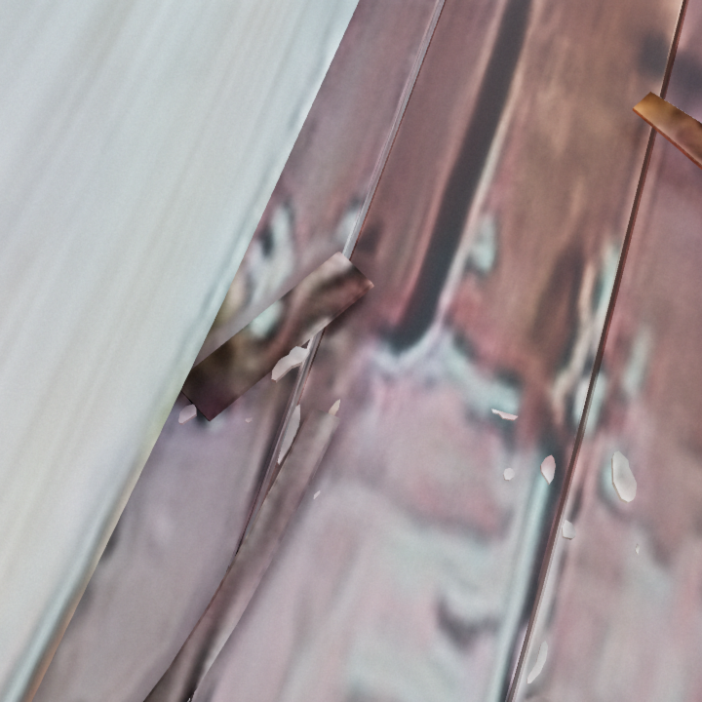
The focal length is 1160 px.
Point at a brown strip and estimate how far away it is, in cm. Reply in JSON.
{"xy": [290, 317], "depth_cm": 37.0}
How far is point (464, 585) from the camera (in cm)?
34.0
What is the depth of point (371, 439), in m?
0.359
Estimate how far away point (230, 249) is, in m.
0.354
